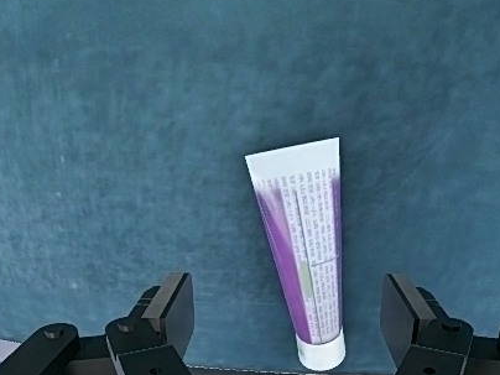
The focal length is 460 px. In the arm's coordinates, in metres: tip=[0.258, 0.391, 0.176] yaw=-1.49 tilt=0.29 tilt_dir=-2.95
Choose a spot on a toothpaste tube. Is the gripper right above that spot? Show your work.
Toothpaste tube: at (306, 197)
Spot straight below the gripper: (279, 162)
Error right in the picture ≈ 0.015 m
Error up in the picture ≈ -0.019 m
Picture right, in the arm's axes = (cos(yaw), sin(yaw)) = (cos(-1.49), sin(-1.49)) = (0.081, -0.997)
Picture up, in the arm's axes = (-sin(yaw), cos(yaw)) = (0.997, 0.081)
Move = error right × picture right + error up × picture up = 0.015 × (0.081, -0.997) + (-0.019) × (0.997, 0.081) = (-0.018, -0.016) m
New position = tip + move = (0.258, 0.391) + (-0.018, -0.016) = (0.240, 0.375) m
Length of the move = √((-0.018)² + (-0.016)²) = 0.024 m
Lined up (within 0.02 m)? 0.024 ≥ 0.02, so no
